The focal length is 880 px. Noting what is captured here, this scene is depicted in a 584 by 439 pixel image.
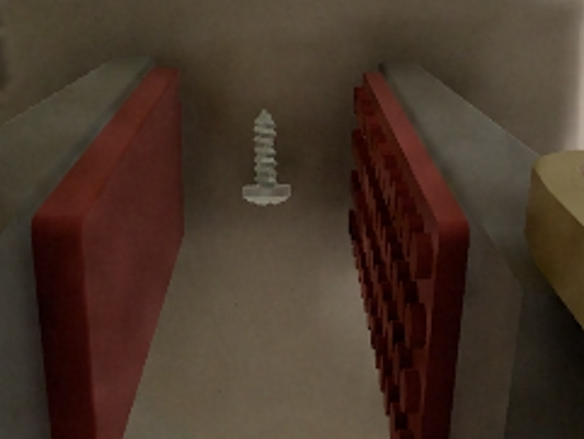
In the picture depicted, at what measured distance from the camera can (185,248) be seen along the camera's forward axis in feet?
0.382

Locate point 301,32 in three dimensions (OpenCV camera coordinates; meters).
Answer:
(0.001, -0.022, 0.107)

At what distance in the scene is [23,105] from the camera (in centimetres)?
11.0

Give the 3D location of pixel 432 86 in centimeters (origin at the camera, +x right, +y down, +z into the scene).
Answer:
(1.5, -1.4, 9.3)

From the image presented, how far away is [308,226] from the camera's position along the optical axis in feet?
0.379

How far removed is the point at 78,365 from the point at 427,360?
23 millimetres

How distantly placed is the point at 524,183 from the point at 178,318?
7.0 centimetres

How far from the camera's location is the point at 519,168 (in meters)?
0.063

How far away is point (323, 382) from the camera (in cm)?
12.3

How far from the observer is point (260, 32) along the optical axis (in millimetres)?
107

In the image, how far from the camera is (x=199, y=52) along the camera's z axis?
0.108m

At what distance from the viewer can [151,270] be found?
3.29 inches
